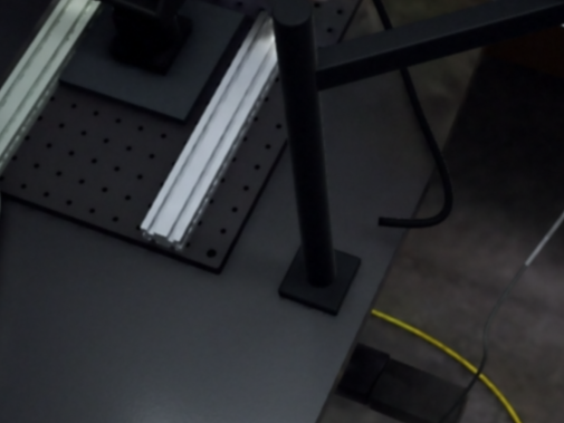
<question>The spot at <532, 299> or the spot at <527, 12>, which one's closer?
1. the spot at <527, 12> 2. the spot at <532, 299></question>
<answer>1</answer>
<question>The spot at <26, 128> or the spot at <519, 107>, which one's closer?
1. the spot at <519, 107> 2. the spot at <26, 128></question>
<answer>2</answer>
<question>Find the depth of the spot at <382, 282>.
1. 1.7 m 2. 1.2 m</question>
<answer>2</answer>
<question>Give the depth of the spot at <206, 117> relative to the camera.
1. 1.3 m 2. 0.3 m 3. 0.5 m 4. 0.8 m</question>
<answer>1</answer>
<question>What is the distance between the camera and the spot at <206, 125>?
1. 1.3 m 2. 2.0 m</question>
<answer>1</answer>
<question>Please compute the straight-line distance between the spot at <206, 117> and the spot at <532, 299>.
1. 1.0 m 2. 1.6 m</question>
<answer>1</answer>
